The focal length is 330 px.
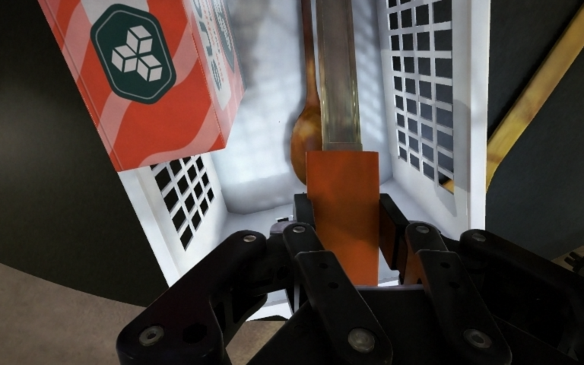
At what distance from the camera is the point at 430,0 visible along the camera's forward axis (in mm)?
175

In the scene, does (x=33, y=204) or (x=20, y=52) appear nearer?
(x=20, y=52)

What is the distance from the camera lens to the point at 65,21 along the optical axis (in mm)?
93

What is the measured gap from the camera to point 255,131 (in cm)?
27.7

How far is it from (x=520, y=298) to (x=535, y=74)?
0.790 ft

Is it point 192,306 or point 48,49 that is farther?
point 48,49

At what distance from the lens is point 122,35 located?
0.10 m

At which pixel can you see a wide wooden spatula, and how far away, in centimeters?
(545, 85), 26.9 centimeters

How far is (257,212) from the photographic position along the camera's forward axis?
30.7 cm

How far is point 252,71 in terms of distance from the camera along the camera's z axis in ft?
0.85

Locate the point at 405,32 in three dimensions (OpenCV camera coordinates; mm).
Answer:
(73, -97, 210)

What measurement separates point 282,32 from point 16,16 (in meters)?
0.19

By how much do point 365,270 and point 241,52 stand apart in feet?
0.62

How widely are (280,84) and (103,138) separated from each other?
17.7 cm

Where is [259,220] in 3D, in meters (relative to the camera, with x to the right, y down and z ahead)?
(-0.029, 0.034, 0.294)

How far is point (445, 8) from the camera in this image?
0.25 m

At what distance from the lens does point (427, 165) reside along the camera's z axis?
11.83 inches

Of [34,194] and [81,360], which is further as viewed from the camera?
[81,360]
